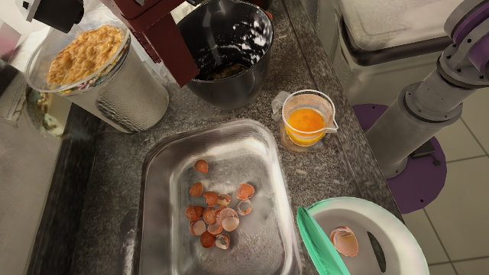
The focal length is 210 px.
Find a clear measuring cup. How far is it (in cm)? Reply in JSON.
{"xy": [311, 102], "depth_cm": 43.7}
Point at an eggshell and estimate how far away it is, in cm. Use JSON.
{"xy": [197, 224], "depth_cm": 57.4}
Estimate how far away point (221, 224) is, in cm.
53.5
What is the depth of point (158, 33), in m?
0.142
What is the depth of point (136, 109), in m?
0.489
